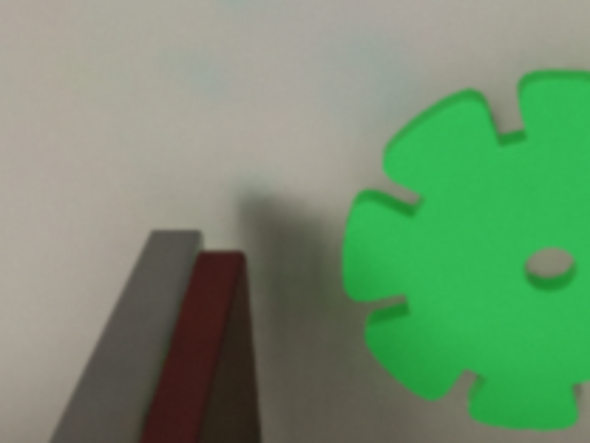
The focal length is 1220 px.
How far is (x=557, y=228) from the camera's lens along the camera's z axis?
94 mm

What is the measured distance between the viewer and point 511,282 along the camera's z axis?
9.7 cm

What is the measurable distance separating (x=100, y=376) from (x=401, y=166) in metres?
0.03

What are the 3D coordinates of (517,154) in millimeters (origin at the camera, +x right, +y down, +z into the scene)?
(17, -5, 91)

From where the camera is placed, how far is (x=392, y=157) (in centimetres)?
9.2

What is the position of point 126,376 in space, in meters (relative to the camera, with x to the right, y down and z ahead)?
(-0.009, 0.008, 0.069)

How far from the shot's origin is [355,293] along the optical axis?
99 millimetres

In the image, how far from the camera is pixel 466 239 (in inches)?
3.74

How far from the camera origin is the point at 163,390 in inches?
2.72

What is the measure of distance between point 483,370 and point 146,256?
0.115ft

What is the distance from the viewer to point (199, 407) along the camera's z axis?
0.07 metres

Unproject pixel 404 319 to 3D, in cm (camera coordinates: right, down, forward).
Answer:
(0.9, 0.8, 10.0)

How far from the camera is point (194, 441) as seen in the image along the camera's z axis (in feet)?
0.21

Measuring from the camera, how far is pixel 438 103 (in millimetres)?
91

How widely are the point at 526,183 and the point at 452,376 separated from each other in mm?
19
